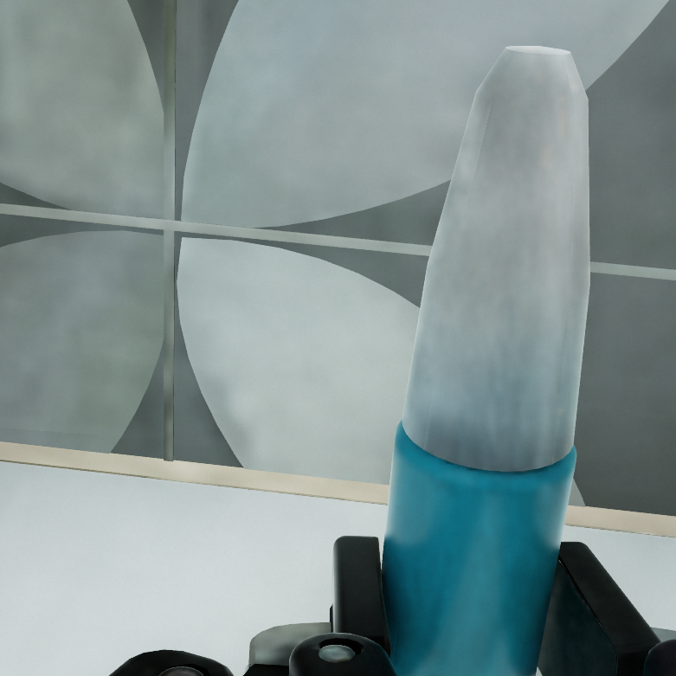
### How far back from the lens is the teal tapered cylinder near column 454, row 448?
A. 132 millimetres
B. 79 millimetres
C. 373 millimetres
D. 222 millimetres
A

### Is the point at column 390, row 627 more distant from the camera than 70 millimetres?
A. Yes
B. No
A

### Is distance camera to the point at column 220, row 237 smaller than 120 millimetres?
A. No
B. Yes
A

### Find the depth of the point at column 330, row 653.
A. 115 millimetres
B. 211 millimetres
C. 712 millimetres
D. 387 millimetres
A

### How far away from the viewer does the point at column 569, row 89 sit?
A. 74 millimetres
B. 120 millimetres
B

